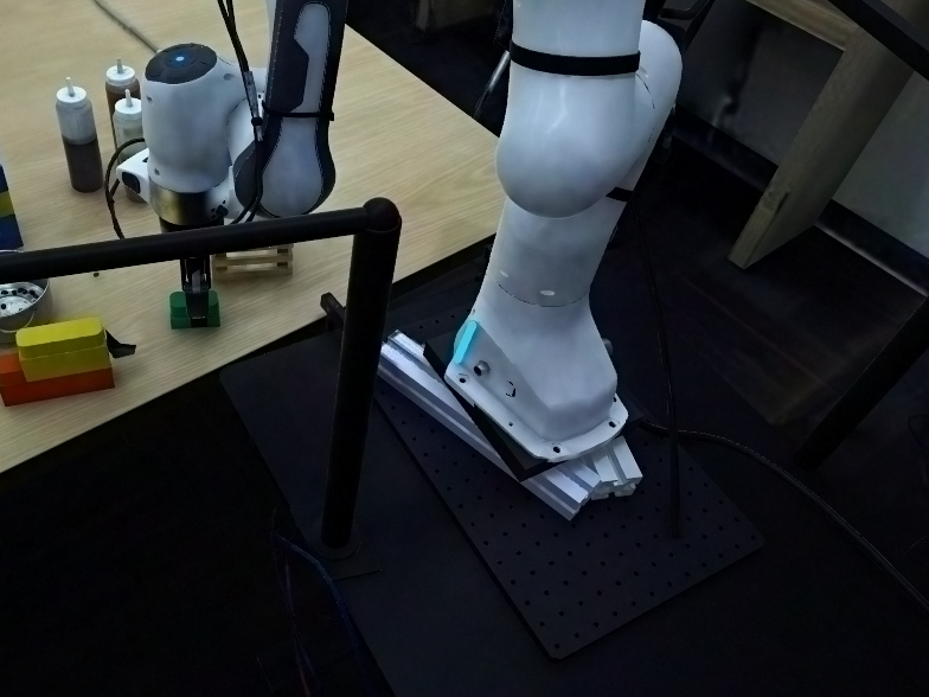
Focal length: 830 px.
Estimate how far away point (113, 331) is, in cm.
107.0
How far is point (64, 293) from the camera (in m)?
1.106
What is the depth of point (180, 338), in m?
1.072
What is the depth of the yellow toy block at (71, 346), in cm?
95.7
